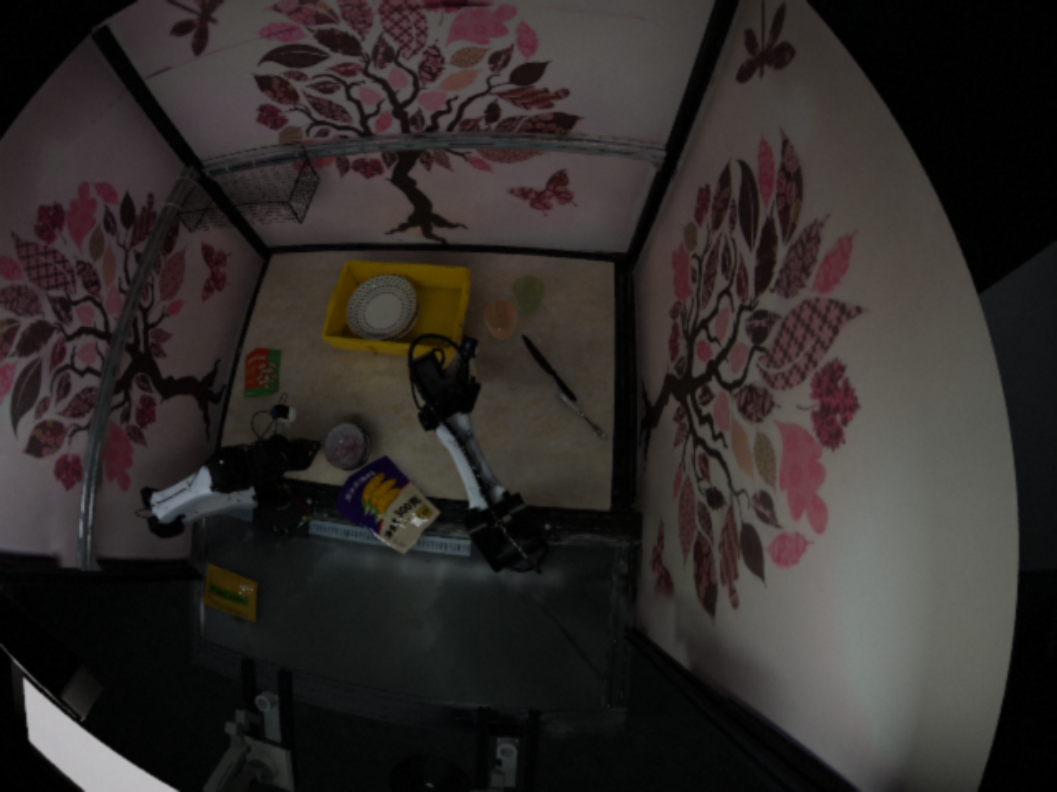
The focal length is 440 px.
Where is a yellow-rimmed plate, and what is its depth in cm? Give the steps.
Location: (390, 297)
Opposite edges: (346, 324), (415, 290)
Apparent size = sqrt((415 - 346)^2 + (324 - 290)^2) = 77 px
Real size: about 20.6 cm
Depth = focal length * real size / apparent size = 440 * 20.6 / 77 = 117.7 cm
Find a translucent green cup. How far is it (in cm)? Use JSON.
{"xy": [527, 292], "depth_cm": 118.9}
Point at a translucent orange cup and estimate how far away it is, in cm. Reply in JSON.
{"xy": [497, 315], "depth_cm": 116.3}
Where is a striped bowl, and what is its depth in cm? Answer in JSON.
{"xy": [350, 438], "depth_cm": 104.2}
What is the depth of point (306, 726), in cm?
145.8
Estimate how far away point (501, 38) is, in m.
0.62
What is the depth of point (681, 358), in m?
0.83
